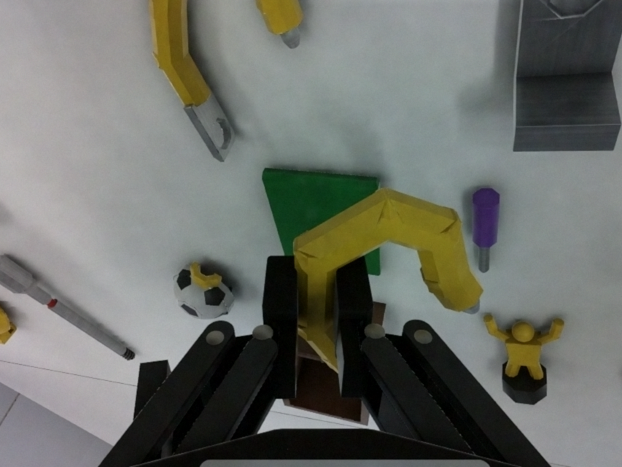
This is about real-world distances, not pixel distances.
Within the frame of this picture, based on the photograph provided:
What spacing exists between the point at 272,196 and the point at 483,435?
15.5 cm

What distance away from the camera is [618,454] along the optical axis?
38.2 centimetres

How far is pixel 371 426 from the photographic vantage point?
0.489m

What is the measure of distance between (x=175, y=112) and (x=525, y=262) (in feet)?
0.563

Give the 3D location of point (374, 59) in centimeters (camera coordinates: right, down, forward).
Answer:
(2.1, -5.8, 16.1)

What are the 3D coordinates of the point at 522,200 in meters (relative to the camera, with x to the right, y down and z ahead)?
(0.085, -0.013, 0.195)

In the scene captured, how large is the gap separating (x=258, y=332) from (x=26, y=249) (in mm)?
326

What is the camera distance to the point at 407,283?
264 mm

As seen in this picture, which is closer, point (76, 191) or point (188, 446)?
point (188, 446)

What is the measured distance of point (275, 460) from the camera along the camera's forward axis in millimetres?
77

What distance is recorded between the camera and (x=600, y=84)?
0.427ft

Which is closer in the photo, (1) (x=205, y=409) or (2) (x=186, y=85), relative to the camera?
(1) (x=205, y=409)

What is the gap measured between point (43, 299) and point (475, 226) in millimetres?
363

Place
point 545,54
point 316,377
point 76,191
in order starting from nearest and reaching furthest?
1. point 545,54
2. point 76,191
3. point 316,377

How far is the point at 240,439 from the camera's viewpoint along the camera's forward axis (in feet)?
0.261

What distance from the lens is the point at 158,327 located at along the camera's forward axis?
418 millimetres

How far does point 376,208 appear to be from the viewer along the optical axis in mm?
107
